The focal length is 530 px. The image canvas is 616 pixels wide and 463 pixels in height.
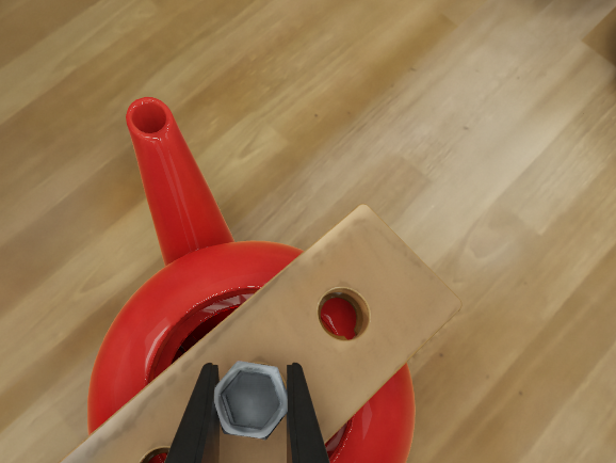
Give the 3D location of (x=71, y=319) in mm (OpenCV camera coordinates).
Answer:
(-105, 39, 231)

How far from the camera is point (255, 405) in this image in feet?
0.37

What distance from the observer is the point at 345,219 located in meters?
0.15

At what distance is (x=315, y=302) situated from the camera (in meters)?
0.14

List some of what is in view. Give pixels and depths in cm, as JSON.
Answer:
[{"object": "grey screw", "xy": [262, 396], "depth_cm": 11.4}]

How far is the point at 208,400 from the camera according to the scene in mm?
102

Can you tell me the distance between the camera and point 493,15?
30.4cm

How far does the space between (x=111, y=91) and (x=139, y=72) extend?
0.058ft

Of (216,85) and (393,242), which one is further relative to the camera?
(216,85)

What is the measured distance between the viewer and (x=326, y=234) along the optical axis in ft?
0.50

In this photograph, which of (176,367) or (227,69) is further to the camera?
(227,69)

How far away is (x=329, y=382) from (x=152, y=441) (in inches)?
1.83

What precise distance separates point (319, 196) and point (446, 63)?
0.10m

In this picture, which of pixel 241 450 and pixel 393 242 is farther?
pixel 393 242

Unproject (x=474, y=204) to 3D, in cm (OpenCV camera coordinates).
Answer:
(8.1, -1.3, 26.5)

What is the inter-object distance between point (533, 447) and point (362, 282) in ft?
0.46

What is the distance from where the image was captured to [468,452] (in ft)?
0.75

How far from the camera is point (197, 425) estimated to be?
9.7 centimetres
